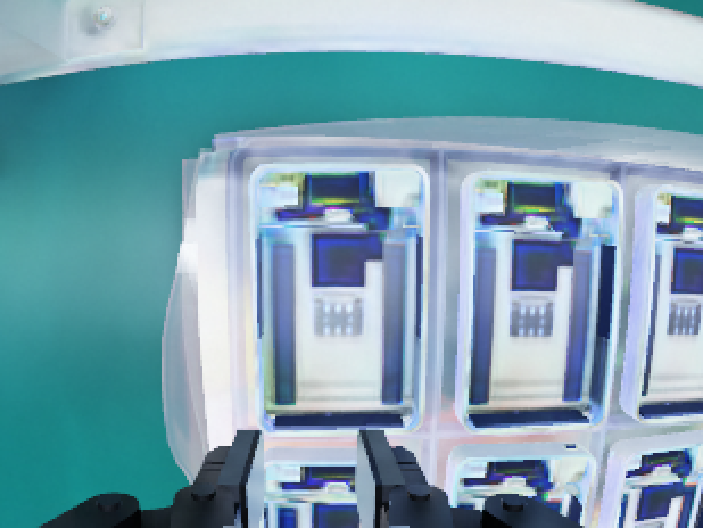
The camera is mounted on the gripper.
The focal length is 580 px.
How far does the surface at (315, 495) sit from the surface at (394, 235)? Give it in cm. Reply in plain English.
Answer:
11.9 centimetres
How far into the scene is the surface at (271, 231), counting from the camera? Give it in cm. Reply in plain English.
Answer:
Close to 23.2 centimetres.
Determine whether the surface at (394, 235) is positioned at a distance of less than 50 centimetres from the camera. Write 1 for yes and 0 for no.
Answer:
1
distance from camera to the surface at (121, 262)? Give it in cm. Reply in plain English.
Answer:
25.7 centimetres.
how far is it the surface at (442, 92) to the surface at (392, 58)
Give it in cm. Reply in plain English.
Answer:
About 2.8 centimetres apart.
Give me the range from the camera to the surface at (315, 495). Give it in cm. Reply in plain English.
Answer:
Close to 24.1 centimetres.
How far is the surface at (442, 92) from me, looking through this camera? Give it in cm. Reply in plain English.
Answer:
That's 26.0 centimetres.
